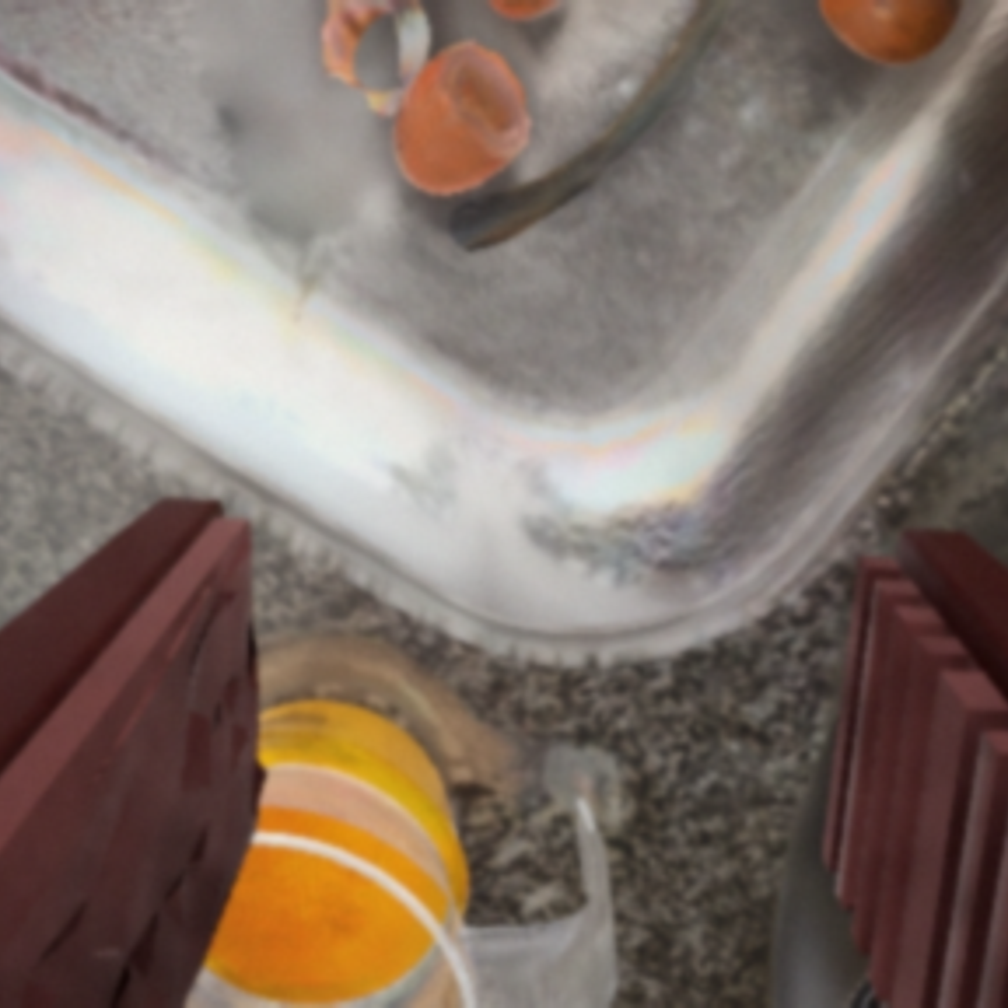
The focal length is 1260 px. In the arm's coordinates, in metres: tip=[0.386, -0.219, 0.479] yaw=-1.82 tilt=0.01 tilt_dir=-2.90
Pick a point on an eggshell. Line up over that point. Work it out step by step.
Eggshell: at (474, 138)
Where the gripper would land: (542, 203)
Error right in the image ≈ -0.024 m
Error up in the image ≈ 0.024 m
Image right, in the arm's axes = (cos(yaw), sin(yaw)) = (cos(-1.82), sin(-1.82)) = (-0.247, -0.969)
Image up, in the arm's axes = (-sin(yaw), cos(yaw)) = (0.969, -0.247)
Move = error right * image right + error up * image up = -0.024 * (-0.247, -0.969) + 0.024 * (0.969, -0.247) = (0.029, 0.017) m
Goal = tip + move = (0.386, -0.219) + (0.029, 0.017) = (0.415, -0.202) m
Distance to move = sqrt(0.029^2 + 0.017^2) = 0.034 m
Lined up to begin with (within 0.02 m)? 0.034 >= 0.02, so no
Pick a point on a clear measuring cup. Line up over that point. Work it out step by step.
Clear measuring cup: at (512, 971)
Where the gripper would land: (542, 203)
Error right in the image ≈ 0.000 m
Error up in the image ≈ -0.157 m
Image right, in the arm's axes = (cos(yaw), sin(yaw)) = (cos(-1.82), sin(-1.82)) = (-0.247, -0.969)
Image up, in the arm's axes = (-sin(yaw), cos(yaw)) = (0.969, -0.247)
Move = error right * image right + error up * image up = 0.000 * (-0.247, -0.969) + (-0.157) * (0.969, -0.247) = (-0.152, 0.039) m
Goal = tip + move = (0.386, -0.219) + (-0.152, 0.039) = (0.234, -0.180) m
Distance to move = sqrt((-0.152)^2 + 0.039^2) = 0.157 m
Lined up to begin with (within 0.02 m)? 0.157 >= 0.02, so no
